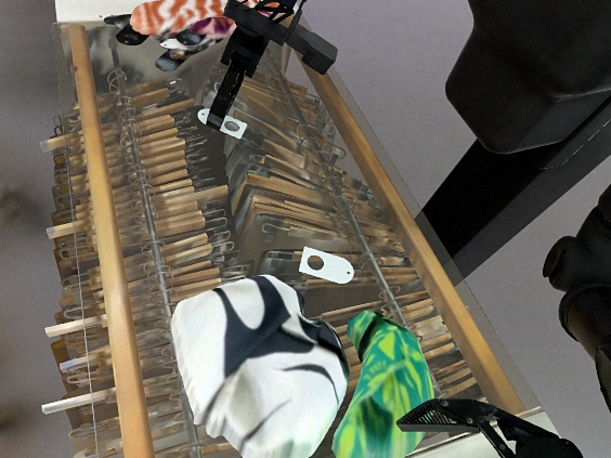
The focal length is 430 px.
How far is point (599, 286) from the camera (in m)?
0.531
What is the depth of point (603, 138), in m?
0.751
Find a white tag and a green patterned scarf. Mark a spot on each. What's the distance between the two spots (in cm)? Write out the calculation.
White tag: pixel (334, 274), depth: about 70.3 cm
Green patterned scarf: pixel (365, 444), depth: about 54.2 cm
Offset across the image: about 19.8 cm
Depth offset = 70.3 - 54.2 = 16.1 cm
Distance = sqrt(offset across the image^2 + depth offset^2) = sqrt(19.8^2 + 16.1^2) = 25.5 cm
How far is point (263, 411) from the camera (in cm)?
53.9
